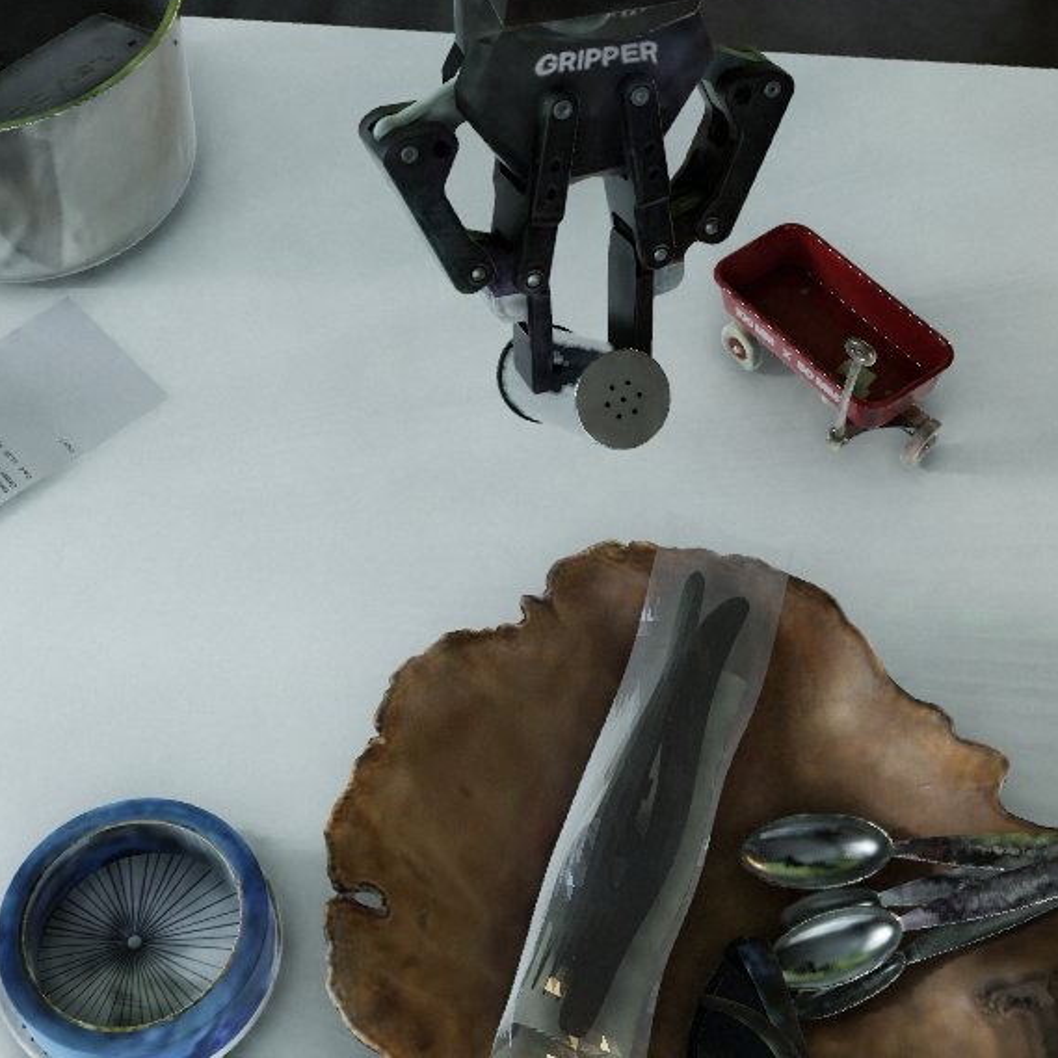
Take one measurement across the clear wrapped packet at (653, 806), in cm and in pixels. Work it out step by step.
Actual size ≈ 4.8 cm
Opposite edges: (580, 783), (711, 825)
Size in the image = √((711 − 580)² + (825 − 783)²) = 138 px
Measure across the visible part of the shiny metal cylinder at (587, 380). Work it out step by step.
Actual size ≈ 3.1 cm
Opposite edges: (570, 432), (601, 340)
Size in the image = √((601 − 570)² + (432 − 340)²) = 97 px
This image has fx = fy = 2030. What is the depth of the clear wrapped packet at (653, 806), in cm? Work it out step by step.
Depth = focal length × actual size ÷ size in the image = 2030 × 4.8 ÷ 138 = 70.6 cm
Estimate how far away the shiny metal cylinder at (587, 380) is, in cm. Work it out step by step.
Depth = focal length × actual size ÷ size in the image = 2030 × 3.1 ÷ 97 = 64.9 cm
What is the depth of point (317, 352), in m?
0.882
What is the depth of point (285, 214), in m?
0.931
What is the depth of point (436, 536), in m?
0.822
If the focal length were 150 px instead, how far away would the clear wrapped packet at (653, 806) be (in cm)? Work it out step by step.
Depth = focal length × actual size ÷ size in the image = 150 × 4.8 ÷ 138 = 5.2 cm
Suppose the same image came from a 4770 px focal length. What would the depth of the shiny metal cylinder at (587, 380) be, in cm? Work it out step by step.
Depth = focal length × actual size ÷ size in the image = 4770 × 3.1 ÷ 97 = 152.4 cm
